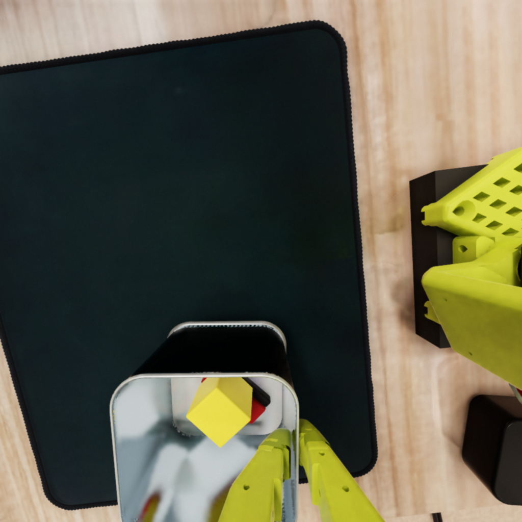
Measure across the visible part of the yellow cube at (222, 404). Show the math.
Physical span ≈ 2.7 cm
Edges: (199, 384), (245, 425)
Apparent span = √((245 − 199)² + (425 − 384)²) = 62 px
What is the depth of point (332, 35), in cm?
11.0
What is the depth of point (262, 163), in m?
0.118
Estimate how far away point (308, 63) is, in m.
0.112
